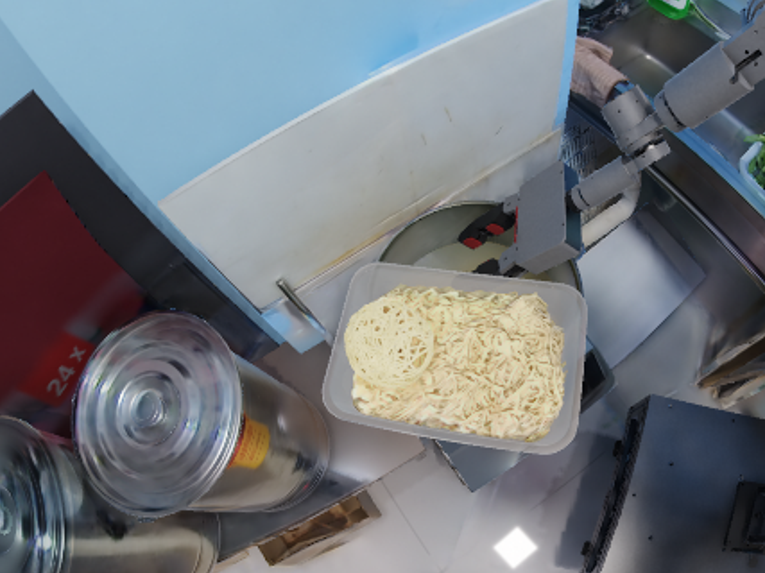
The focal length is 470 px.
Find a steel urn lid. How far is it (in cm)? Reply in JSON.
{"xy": [163, 461], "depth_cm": 65.9}
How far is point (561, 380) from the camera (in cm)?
65.5
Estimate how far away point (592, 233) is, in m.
1.475
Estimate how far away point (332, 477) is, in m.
1.073
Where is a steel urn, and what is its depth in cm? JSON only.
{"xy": [147, 561], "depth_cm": 73.5}
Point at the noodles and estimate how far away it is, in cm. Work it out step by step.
Position in the image: (395, 346)
Edges: (388, 300), (388, 388)
Apparent size = 388 - 300 = 88 px
True size ≈ 13.5 cm
Distance = focal length * true size / apparent size = 470 * 13.5 / 88 = 72.1 cm
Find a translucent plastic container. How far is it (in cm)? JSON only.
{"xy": [570, 303], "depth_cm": 69.0}
